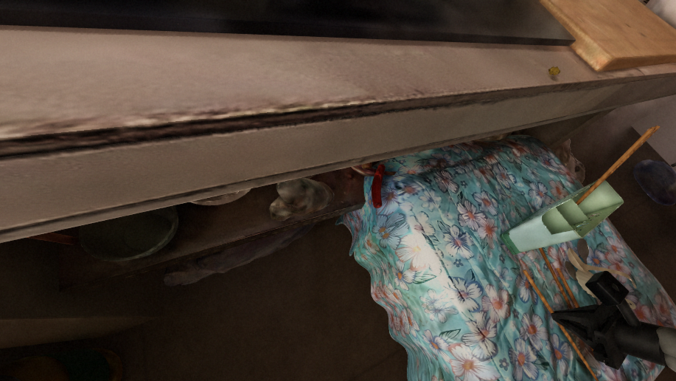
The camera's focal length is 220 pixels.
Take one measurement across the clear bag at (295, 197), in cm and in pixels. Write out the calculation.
Actual size ≈ 14.5 cm
Endpoints: (272, 203), (331, 190)
Size in the image = √((331 - 272)² + (203 - 190)²) = 60 px
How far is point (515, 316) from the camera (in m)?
0.46
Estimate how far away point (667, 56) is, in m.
0.37
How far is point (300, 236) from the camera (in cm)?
76.9
